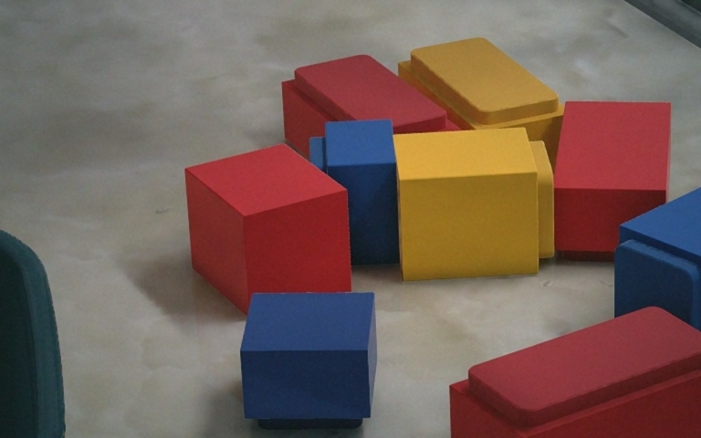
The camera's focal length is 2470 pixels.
Query: depth of the yellow toy brick at [472, 189]
Answer in inches.
Result: 26.9
Query: Measure the red toy brick at [237, 224] to the small blue toy brick at [319, 346], straight line. Answer in inches.
Result: 2.7
Query: Find the distance between the small blue toy brick at [319, 346] and the camera. Answer in inches.
Result: 24.1
Query: what depth is the red toy brick at [237, 224] at
Answer in inches.
Result: 26.4
Query: Could you check if point [326, 11] is closer to the camera than 20 in? (Y/N)
Result: N
Query: From the viewpoint of this shot, is point [567, 165] under 20 in away? (Y/N)
Result: N
Query: nearer the camera? point [447, 380] or point [169, 182]
Result: point [447, 380]
Query: Is point [364, 234] out past 47 in from the camera? (Y/N)
Result: N
